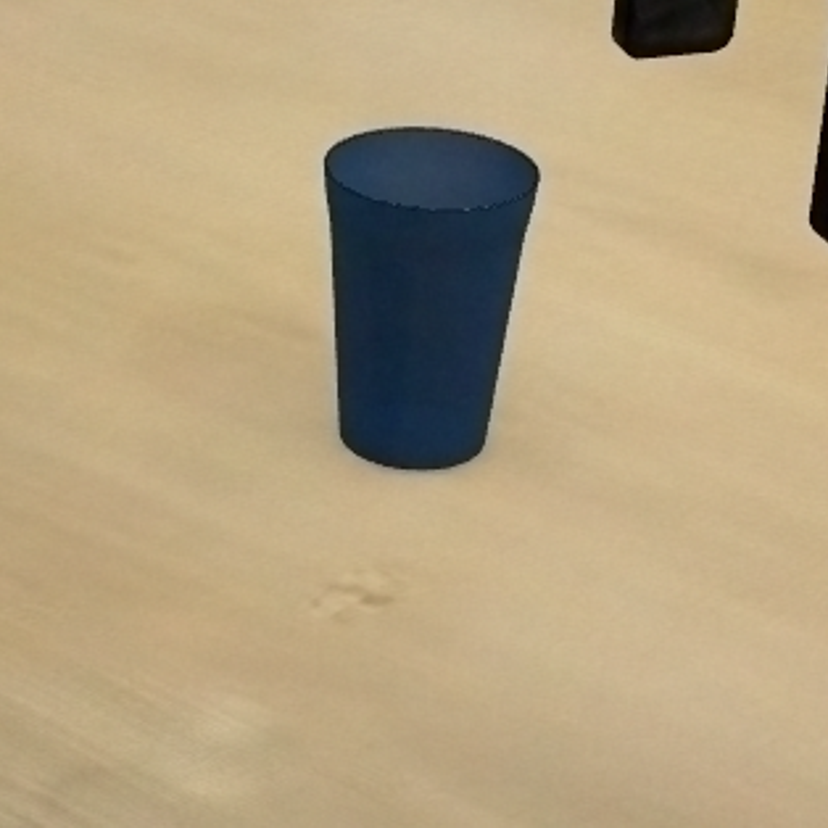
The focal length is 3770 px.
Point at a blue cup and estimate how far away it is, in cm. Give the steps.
Pixel: (415, 352)
Edges: (432, 126), (432, 468)
Size in the image = 468 - 126 = 342 px
True size ≈ 13.8 cm
Depth = focal length * true size / size in the image = 3770 * 13.8 / 342 = 152.1 cm
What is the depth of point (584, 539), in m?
1.451
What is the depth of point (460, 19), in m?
1.988
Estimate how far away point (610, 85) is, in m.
1.912
